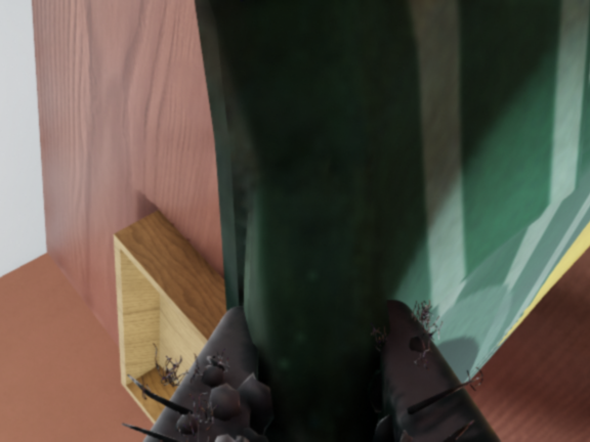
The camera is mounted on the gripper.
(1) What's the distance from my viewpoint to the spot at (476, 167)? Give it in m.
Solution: about 0.127 m
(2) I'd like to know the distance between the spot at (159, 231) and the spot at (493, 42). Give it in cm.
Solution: about 56.2 cm
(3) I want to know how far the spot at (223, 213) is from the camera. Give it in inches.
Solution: about 3.5 in
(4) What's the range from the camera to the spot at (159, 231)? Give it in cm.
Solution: about 65.9 cm
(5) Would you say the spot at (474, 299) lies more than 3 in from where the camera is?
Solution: yes
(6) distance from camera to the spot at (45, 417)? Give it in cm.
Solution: about 85.7 cm
